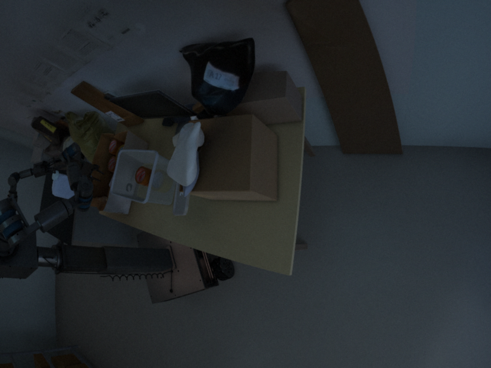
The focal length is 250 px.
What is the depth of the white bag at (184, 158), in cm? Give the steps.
Physical size: about 23.3 cm
Edge pixels: (177, 182), (198, 121)
Size in the image = sqrt((198 - 177)^2 + (182 - 121)^2) = 65 px
Depth = focal length * physical size / size in the image = 250 * 23.3 / 65 = 89.6 cm
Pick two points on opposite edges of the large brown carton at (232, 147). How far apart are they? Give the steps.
Physical size: about 33.2 cm
Edge pixels: (232, 115), (232, 200)
Size in the image = 200 - 115 = 85 px
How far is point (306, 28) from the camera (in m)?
0.68
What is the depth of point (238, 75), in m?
0.80
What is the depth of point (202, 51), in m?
0.80
